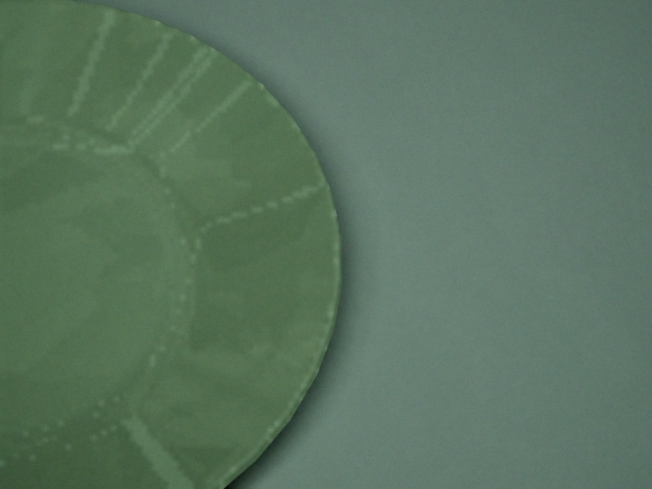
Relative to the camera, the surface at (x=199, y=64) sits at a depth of 40.3 cm.
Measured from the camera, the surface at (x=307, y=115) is 41.4 cm away.
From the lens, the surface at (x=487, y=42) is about 43.1 cm away.
